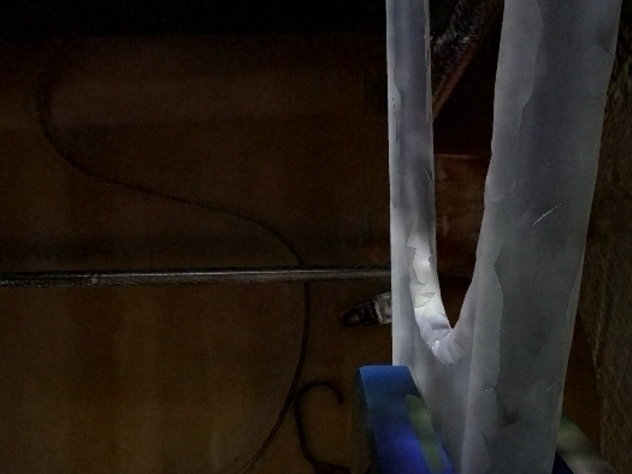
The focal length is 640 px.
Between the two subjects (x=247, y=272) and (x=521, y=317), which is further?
(x=247, y=272)

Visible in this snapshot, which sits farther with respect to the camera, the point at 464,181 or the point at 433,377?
the point at 464,181

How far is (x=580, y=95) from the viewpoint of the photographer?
39 mm

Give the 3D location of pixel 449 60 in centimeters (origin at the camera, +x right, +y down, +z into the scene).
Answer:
(8.2, -10.8, 39.6)

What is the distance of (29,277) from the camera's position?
621 millimetres

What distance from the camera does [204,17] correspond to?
385mm

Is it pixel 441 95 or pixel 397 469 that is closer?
pixel 397 469

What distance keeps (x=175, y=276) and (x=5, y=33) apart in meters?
0.282

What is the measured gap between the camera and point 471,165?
71.9 cm

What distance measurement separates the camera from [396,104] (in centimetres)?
9.9

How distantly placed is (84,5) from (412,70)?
32.5 centimetres

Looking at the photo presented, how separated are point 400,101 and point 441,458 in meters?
0.058

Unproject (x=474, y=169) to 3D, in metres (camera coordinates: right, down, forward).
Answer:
(0.177, -0.076, 0.717)

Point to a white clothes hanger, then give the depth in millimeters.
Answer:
(497,390), 46 millimeters

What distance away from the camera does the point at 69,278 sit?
0.620 m

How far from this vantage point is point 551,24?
3.8 centimetres

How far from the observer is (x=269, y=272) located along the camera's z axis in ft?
2.037

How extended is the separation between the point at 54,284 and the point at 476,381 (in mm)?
634
